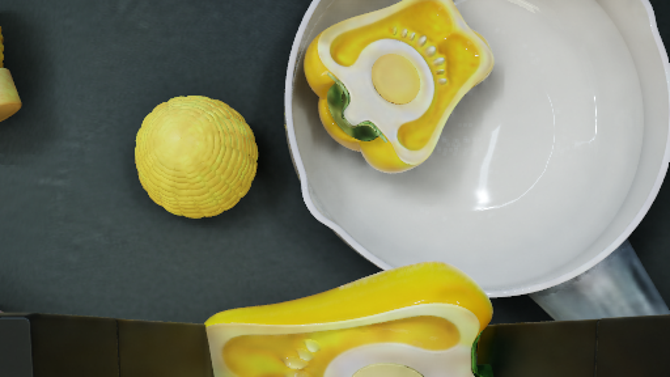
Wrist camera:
How far is pixel column 643, row 338 located from the yellow ridged toy food at column 189, row 134?
133mm
How distant is pixel column 313, row 189 from pixel column 73, row 41?
96mm
depth of the yellow ridged toy food at column 189, row 134
182mm
